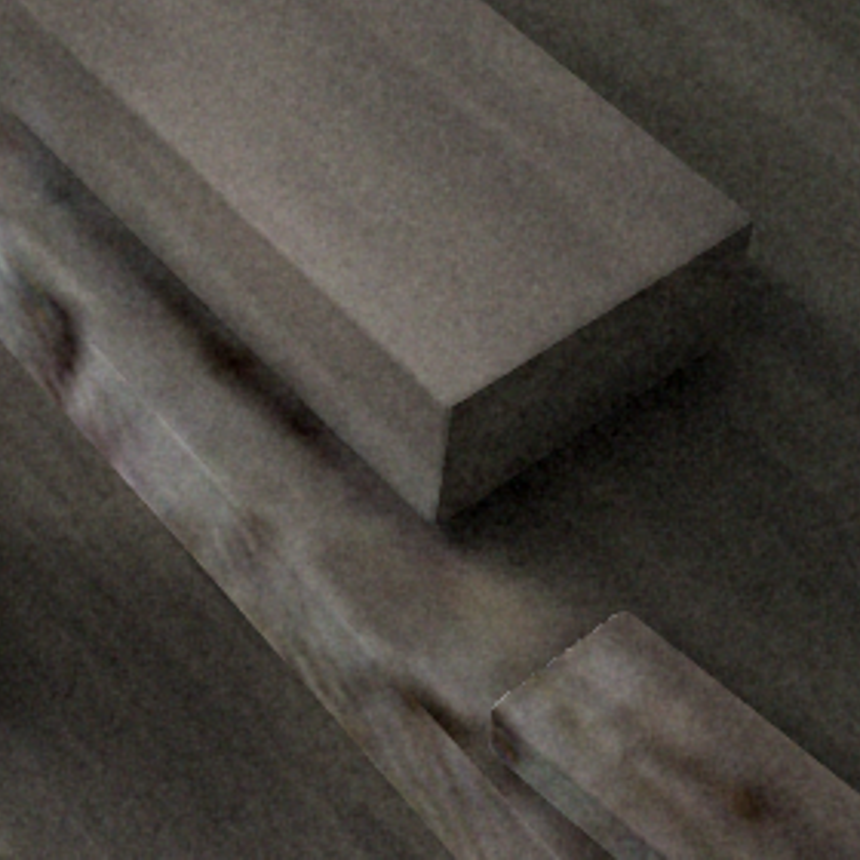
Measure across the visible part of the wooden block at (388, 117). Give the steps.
True size ≈ 7.4 cm
Edges: (205, 305), (493, 11)
Size in pixels = √((493 - 205)² + (305 - 11)²) = 412 px
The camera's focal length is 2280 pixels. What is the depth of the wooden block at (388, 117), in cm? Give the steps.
Distance from the camera = focal length × true size / size in pixels = 2280 × 7.4 / 412 = 41.0 cm
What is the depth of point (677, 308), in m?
0.382
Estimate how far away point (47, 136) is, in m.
0.417
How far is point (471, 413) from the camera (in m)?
0.352
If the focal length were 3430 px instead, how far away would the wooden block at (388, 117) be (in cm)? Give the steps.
Distance from the camera = focal length × true size / size in pixels = 3430 × 7.4 / 412 = 61.6 cm
